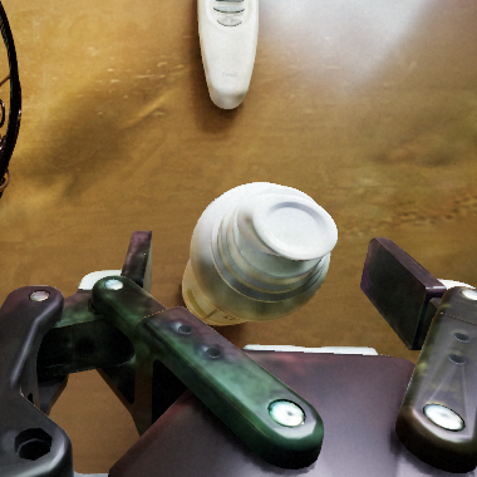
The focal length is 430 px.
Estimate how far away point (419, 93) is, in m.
0.359
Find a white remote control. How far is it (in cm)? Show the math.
Pixel: (227, 78)
Edge pixels: (199, 35), (257, 35)
Apparent size = 257 - 199 = 58 px
Physical size: about 4.6 cm
Depth = focal length * physical size / apparent size = 430 * 4.6 / 58 = 34.1 cm
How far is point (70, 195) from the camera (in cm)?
33.7
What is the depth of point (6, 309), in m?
0.102
